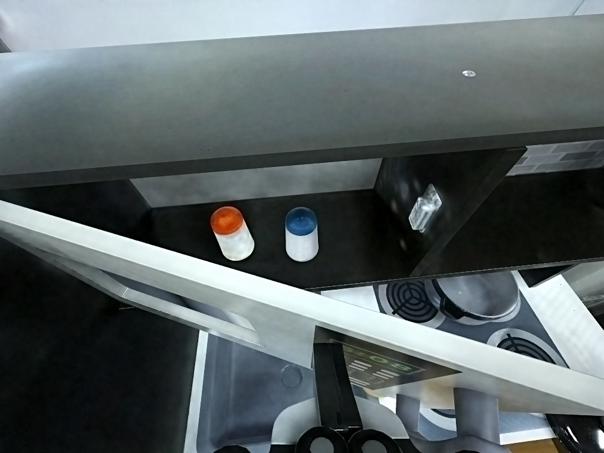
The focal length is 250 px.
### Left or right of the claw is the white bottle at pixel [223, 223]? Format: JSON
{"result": "left"}

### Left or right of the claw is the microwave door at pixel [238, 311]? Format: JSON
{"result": "left"}

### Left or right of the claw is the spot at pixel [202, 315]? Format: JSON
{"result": "left"}

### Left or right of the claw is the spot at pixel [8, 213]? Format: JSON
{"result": "left"}

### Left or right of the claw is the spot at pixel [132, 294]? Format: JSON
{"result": "left"}

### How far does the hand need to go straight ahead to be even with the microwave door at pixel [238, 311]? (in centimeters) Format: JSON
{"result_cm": 1.2}

